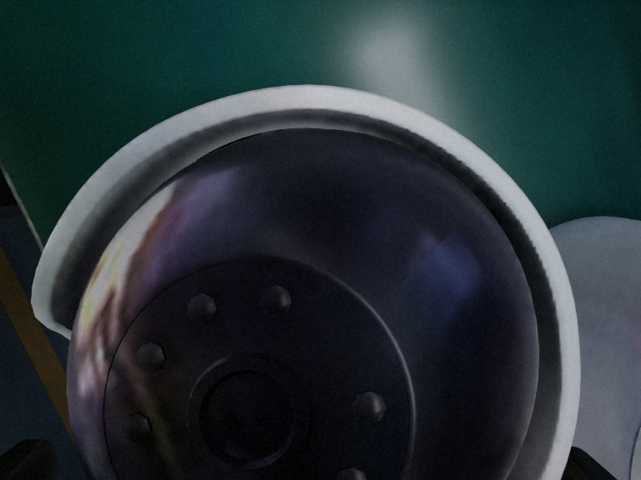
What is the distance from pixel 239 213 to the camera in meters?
0.060

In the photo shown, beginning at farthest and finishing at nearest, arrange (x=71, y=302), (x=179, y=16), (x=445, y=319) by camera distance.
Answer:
(x=179, y=16)
(x=71, y=302)
(x=445, y=319)

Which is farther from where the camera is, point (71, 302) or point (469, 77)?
point (469, 77)

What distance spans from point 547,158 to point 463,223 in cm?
14.6

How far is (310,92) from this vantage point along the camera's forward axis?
2.72 inches

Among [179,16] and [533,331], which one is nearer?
[533,331]

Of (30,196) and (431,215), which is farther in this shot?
(30,196)

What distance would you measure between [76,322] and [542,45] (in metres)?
0.182

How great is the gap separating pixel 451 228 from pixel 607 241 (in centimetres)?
12.1

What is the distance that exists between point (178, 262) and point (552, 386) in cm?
6.1

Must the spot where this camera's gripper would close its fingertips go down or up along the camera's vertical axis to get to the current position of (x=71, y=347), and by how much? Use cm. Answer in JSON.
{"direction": "up", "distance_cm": 2.7}

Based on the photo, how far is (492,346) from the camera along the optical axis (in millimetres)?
60

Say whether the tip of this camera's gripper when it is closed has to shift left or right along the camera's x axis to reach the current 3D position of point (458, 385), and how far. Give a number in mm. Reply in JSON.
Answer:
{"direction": "right", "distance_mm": 18}

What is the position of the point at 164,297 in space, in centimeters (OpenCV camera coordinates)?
(-1.8, 0.7, 5.9)

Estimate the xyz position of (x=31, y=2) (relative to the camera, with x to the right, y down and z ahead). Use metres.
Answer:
(-0.100, -0.083, 0.179)

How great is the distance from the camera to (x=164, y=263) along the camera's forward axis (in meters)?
0.060

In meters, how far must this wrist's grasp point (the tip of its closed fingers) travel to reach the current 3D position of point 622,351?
0.078

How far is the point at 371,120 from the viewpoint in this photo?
0.238 feet

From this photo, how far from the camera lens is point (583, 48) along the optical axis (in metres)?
0.187

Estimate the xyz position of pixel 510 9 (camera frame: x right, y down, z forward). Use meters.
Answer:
(0.068, -0.083, 0.185)

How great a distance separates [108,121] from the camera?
185 mm

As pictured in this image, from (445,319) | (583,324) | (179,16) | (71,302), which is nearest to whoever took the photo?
(445,319)

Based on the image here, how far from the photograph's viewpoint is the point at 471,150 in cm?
7.4

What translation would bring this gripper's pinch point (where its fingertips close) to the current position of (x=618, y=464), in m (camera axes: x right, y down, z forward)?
(0.068, 0.007, 0.016)

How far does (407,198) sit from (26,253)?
103.0 cm

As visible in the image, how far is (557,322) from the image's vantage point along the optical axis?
0.079 metres

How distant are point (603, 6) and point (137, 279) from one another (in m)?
0.196
